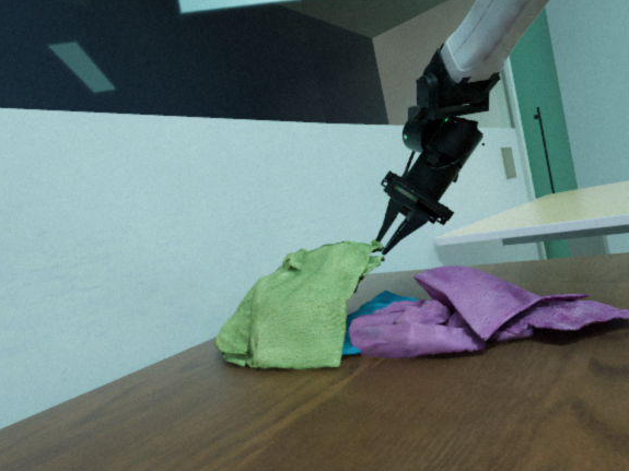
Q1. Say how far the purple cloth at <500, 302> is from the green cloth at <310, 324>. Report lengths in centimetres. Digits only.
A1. 20.0

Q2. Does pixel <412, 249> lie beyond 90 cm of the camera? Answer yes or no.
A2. yes

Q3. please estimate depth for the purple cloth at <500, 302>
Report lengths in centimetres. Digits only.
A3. 43.5

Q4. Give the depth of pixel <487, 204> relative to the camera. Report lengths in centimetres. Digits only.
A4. 169.0

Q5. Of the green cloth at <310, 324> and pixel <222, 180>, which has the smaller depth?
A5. green cloth at <310, 324>

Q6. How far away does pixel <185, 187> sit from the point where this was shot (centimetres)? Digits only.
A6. 70.9

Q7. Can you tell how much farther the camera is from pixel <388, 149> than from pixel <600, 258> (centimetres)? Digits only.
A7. 51.3

